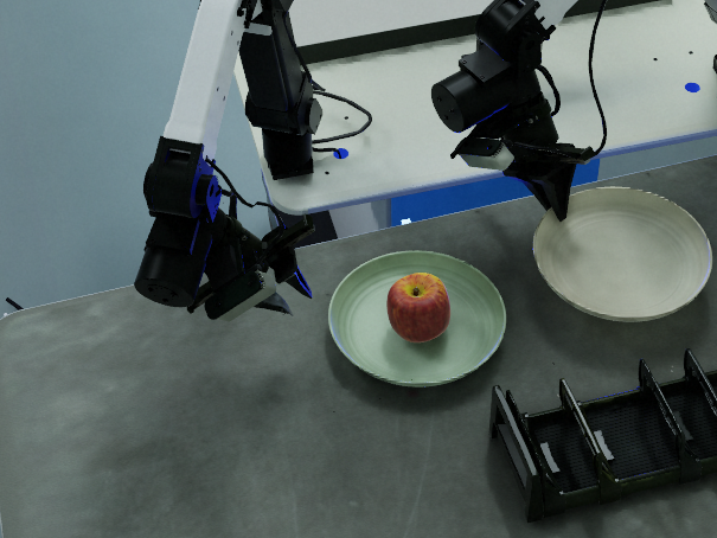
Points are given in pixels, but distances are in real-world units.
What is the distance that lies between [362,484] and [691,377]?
36.3cm

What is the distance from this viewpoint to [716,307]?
1.785 metres

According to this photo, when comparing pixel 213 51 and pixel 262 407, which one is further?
pixel 262 407

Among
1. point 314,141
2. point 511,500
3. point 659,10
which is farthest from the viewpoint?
point 659,10

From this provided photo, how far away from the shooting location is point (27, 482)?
164.0 centimetres

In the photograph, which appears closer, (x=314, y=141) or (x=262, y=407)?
(x=262, y=407)

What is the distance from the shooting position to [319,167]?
1.947 metres

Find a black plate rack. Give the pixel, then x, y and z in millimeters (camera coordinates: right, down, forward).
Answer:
(559, 449), at (208, 186, 1645)

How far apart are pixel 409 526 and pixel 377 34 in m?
0.740

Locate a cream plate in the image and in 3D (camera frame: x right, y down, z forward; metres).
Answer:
[645,254], at (0.325, -0.017, 1.797)

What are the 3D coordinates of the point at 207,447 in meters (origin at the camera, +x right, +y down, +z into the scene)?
(-0.160, 0.189, 1.667)

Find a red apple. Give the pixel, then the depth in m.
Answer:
(417, 308), 1.703 m

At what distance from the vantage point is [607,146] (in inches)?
77.46

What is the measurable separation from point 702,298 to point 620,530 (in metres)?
0.331

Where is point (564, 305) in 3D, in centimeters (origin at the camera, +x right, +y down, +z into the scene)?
(23.3, 4.0, 179.2)

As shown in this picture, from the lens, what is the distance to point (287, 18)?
1.695 metres

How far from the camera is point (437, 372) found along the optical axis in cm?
172.3

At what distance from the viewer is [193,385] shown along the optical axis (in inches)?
67.85

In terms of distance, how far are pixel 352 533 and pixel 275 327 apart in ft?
0.938

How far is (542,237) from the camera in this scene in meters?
1.801
